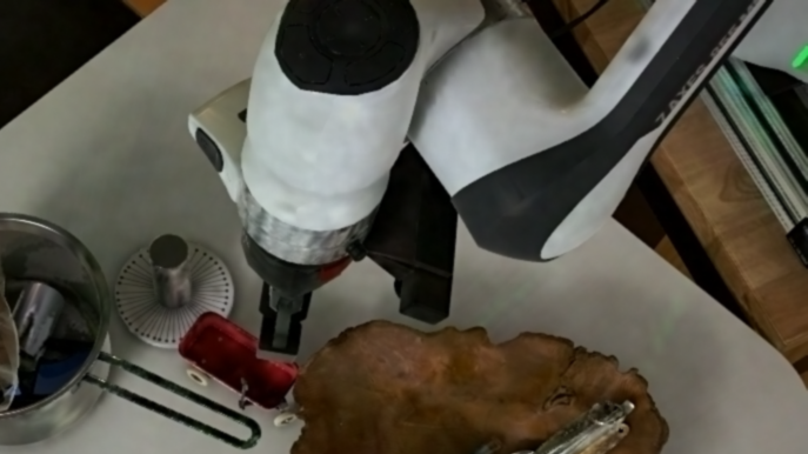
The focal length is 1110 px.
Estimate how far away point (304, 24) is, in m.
0.54
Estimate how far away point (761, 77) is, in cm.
106.6
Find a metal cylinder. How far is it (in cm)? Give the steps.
Pixel: (175, 267)
Edges: (151, 273), (190, 269)
Span in the image = √((190 - 151)² + (273 - 269)²) = 39 px
Real span ≈ 3.2 cm
Distance from the camera = focal length × real span / span in the image = 1110 × 3.2 / 39 = 91.1 cm
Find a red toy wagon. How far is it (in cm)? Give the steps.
Pixel: (228, 346)
Edges: (186, 334), (284, 396)
Span in the image = √((284 - 186)² + (396 - 334)²) = 116 px
Real span ≈ 9.7 cm
Distance from the camera = focal length × real span / span in the image = 1110 × 9.7 / 116 = 92.8 cm
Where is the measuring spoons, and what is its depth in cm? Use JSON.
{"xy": [582, 446], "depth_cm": 92.8}
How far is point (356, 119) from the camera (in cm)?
54.6
